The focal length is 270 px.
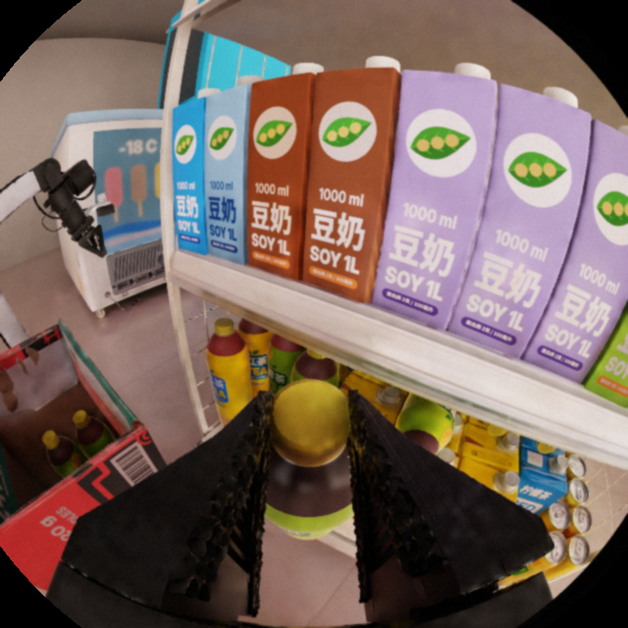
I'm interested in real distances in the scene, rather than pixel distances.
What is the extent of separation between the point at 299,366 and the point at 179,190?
28.5 cm

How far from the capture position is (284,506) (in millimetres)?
93

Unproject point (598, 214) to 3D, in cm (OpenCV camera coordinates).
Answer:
(17.5, -6.2, 9.0)

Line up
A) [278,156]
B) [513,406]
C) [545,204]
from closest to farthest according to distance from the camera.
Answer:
1. [545,204]
2. [513,406]
3. [278,156]

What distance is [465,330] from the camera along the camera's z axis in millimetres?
175

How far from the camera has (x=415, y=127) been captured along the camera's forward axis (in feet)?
0.441

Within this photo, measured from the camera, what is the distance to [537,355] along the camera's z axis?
149mm

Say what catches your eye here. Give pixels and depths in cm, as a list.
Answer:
- purple carton (421, 186): 15.1 cm
- brown carton (272, 103): 17.0 cm
- yellow bottle (233, 389): 42.3 cm
- blue carton (184, 213): 28.0 cm

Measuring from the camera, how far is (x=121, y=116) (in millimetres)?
669

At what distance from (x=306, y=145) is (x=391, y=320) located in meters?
0.148

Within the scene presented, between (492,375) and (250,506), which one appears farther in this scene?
(492,375)

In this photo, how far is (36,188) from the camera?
0.951ft

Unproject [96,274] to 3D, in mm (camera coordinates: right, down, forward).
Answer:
(-925, -169, 875)

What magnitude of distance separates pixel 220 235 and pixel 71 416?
17.36 inches

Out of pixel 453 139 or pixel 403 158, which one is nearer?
pixel 453 139

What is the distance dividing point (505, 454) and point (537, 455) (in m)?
0.063

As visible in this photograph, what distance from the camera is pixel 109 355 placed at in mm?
794

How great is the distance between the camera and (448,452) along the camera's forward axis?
0.263 m
